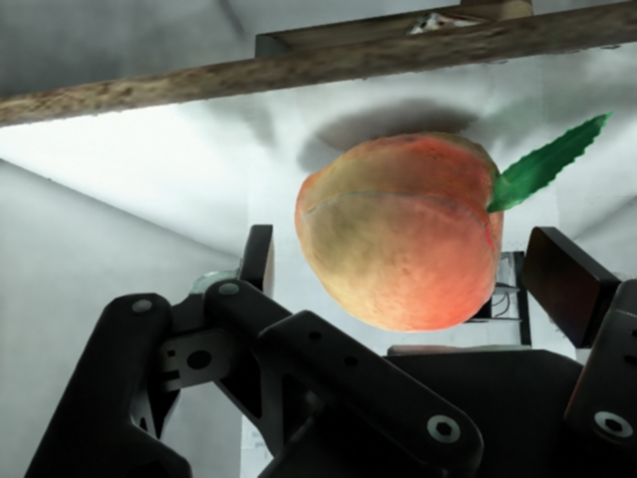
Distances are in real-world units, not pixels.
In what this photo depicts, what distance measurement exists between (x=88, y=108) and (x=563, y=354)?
3.871ft

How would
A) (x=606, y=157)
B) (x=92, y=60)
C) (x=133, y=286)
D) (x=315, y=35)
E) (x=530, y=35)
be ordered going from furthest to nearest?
(x=315, y=35), (x=133, y=286), (x=92, y=60), (x=606, y=157), (x=530, y=35)

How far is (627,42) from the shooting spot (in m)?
0.118

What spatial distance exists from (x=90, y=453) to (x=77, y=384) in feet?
0.050

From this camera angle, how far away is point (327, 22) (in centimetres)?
44.3

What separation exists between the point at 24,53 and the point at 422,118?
181mm

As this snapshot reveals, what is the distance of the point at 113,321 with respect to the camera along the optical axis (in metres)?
0.093

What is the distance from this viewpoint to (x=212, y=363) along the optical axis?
104mm

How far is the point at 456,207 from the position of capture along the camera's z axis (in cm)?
13.2

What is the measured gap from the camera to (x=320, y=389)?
7.5 centimetres

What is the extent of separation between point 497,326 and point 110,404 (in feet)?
3.880

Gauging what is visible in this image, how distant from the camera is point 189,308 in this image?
107 mm

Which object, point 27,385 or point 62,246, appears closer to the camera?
point 27,385

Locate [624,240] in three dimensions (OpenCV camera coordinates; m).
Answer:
(0.178, 0.001, 0.264)

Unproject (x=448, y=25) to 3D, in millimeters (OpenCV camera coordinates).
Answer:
(188, -310, 656)

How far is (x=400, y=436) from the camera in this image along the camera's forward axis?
6.4 centimetres

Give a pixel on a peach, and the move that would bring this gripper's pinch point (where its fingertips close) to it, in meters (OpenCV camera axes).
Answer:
(364,240), offset (-0.013, 0.003, -0.024)

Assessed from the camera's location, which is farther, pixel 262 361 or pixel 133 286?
pixel 133 286
